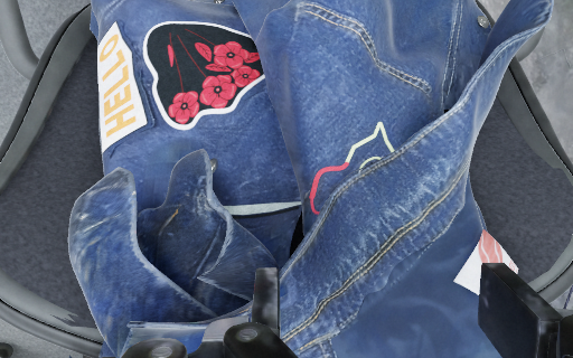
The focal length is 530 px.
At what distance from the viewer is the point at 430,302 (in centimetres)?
32.8

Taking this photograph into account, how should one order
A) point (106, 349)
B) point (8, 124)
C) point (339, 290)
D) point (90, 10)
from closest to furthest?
point (339, 290), point (106, 349), point (90, 10), point (8, 124)

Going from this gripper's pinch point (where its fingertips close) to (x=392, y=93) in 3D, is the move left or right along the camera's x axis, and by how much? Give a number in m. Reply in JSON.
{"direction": "right", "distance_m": 0.041}

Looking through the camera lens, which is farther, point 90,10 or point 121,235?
point 90,10

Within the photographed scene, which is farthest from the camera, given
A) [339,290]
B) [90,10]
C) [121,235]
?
[90,10]

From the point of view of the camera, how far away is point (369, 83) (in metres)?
0.340

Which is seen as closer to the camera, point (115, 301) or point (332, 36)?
point (115, 301)

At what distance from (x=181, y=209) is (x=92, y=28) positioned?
0.293 meters

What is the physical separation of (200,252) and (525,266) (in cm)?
21.8

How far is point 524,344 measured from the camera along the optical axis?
0.440ft

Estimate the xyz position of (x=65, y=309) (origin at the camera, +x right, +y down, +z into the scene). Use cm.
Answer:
(-15.0, 8.9, 35.9)

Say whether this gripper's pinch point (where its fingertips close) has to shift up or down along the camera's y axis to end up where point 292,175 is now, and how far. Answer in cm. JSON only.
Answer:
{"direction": "up", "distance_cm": 3.8}

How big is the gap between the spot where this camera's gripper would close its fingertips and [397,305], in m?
0.171

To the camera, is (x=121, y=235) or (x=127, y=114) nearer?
(x=121, y=235)

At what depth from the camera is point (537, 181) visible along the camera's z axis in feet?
1.304

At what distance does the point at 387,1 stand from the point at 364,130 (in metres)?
0.115

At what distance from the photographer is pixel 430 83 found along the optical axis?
38.0cm

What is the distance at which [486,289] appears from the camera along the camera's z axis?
158 mm

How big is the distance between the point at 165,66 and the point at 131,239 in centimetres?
19.2

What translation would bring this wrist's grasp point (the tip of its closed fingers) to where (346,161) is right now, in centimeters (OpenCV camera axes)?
(0.8, -4.6, 15.9)

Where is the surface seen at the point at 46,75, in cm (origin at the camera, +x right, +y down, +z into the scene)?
(-22.8, -9.8, 50.1)

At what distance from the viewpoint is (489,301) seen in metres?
0.156

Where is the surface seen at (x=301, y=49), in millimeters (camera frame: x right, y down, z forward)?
(10, -85, 346)

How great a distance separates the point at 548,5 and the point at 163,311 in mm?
342

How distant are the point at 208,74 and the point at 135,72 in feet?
0.211

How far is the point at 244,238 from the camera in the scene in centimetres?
29.9

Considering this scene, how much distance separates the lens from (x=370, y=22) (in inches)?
14.11
